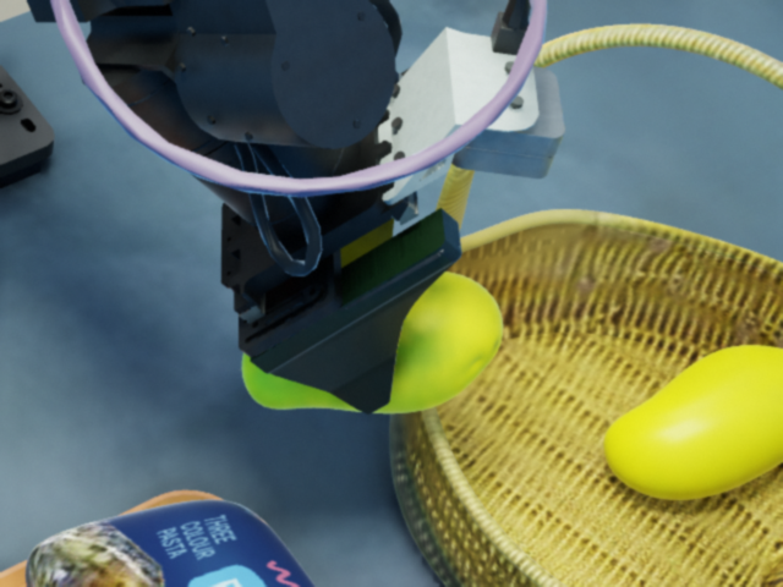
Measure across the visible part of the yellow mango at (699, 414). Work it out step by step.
True span ≈ 6.2 cm
Opposite edges: (679, 374), (736, 487)
Apparent span = √((736 − 679)² + (487 − 374)²) = 127 px
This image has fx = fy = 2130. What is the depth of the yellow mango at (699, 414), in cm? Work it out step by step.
Distance = focal length × true span ÷ apparent span = 2130 × 6.2 ÷ 127 = 104.0 cm
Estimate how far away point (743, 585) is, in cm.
103.0
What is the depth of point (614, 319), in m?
1.112
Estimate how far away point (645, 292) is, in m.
1.102
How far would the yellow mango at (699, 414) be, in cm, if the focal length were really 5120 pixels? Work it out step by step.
Distance = focal length × true span ÷ apparent span = 5120 × 6.2 ÷ 127 = 250.0 cm
